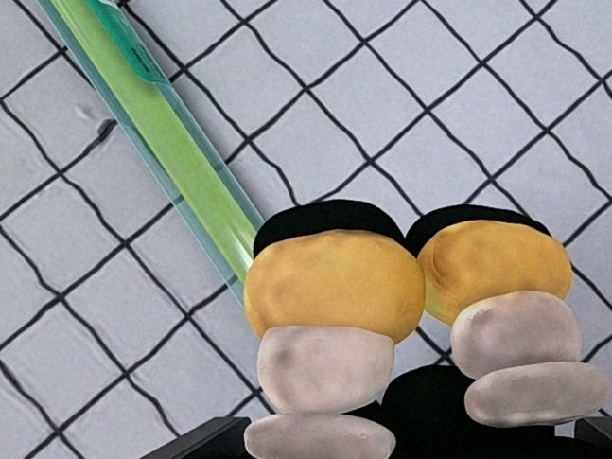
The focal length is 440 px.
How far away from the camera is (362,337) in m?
0.07

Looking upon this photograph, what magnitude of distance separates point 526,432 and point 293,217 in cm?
6.1

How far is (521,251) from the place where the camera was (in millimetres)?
79

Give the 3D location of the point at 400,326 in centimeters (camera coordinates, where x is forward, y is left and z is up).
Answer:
(7.5, -1.8, -1.7)

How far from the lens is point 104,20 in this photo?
0.740 feet

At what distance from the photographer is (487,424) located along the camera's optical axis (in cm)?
7.3

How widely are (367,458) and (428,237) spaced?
0.156ft

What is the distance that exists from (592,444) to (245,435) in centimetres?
6.4

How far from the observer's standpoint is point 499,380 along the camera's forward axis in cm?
6.7

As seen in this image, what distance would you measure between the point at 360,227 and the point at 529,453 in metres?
0.05

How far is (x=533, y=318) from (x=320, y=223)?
0.04 m

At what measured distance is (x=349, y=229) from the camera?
0.264 ft

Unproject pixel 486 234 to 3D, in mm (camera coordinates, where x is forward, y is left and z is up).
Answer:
(82, -37, -1)

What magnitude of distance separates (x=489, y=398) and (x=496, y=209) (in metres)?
0.04

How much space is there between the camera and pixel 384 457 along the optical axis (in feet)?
0.21

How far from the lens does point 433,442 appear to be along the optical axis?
7.7 centimetres

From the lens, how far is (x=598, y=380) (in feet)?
0.20

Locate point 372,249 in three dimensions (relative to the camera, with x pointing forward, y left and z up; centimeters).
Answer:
(7.4, -1.2, -0.4)
